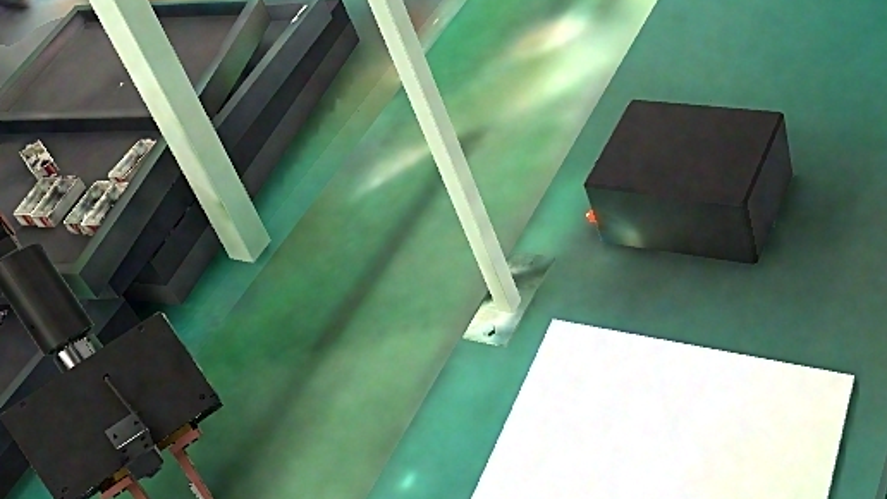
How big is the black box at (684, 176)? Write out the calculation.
Physical span ≈ 17.2 cm
Edge pixels: (594, 163), (785, 191)
Span in the image = √((785 − 594)² + (191 − 163)²) = 193 px
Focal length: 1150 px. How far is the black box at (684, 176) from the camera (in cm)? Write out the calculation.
Distance = focal length × physical span ÷ span in the image = 1150 × 17.2 ÷ 193 = 102.5 cm
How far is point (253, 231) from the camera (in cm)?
116.1
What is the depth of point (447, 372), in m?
0.99
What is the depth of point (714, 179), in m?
0.97
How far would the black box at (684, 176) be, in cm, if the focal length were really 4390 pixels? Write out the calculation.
Distance = focal length × physical span ÷ span in the image = 4390 × 17.2 ÷ 193 = 391.2 cm
